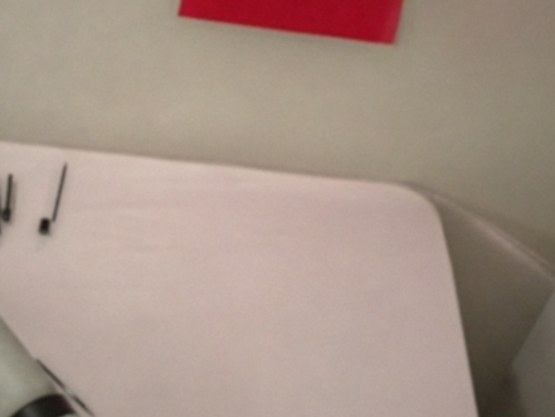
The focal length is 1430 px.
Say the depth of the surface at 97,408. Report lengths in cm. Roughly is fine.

132 cm

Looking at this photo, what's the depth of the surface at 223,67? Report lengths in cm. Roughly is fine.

145 cm

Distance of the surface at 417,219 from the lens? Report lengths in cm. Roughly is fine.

157 cm

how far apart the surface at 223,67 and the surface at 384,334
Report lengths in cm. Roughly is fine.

31 cm

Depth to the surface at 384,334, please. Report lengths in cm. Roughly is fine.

146 cm

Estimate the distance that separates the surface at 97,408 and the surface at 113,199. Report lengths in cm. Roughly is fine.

26 cm

